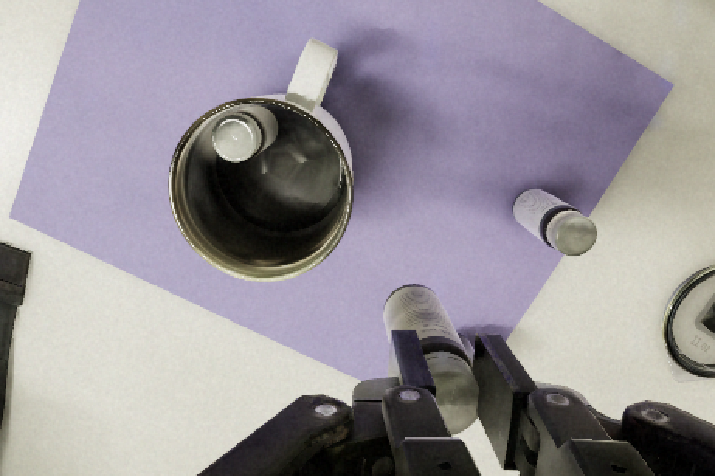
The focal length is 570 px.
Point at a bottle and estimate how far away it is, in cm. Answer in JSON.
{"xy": [529, 211], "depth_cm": 32.5}
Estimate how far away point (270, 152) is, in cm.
34.1
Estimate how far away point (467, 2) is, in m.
0.320
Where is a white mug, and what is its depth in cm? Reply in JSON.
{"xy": [252, 227], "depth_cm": 34.5}
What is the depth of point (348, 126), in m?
0.343
